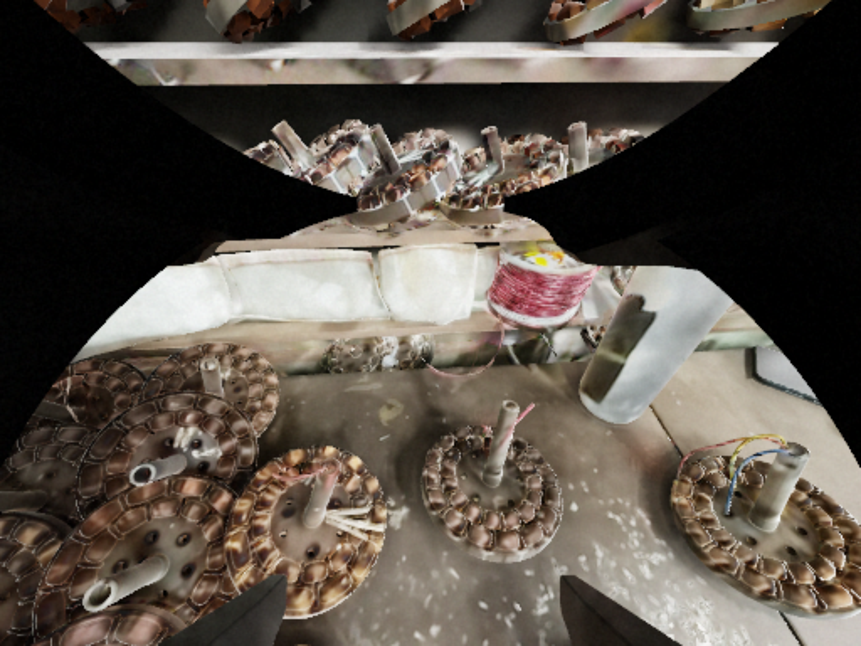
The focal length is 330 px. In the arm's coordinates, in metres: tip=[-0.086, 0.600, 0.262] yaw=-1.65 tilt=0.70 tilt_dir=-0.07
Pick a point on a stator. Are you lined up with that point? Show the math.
Stator: at (268, 513)
Where the gripper would land, going straight down: (429, 634)
Gap right in the picture: about -0.141 m
Gap up in the picture: about 0.074 m
Picture right, in the arm's axes = (cos(yaw), sin(yaw)) = (cos(-1.65), sin(-1.65)) = (-0.079, -0.997)
Picture up, in the arm's axes = (-sin(yaw), cos(yaw)) = (0.997, -0.079)
Move = gap right * picture right + gap up * picture up = -0.141 * (-0.079, -0.997) + 0.074 * (0.997, -0.079) = (0.085, 0.135) m
Goal = tip + move = (-0.086, 0.600) + (0.085, 0.135) = (-0.001, 0.735) m
Distance to move = sqrt(0.085^2 + 0.135^2) = 0.160 m
Lined up (within 0.02 m)? 0.160 >= 0.02, so no
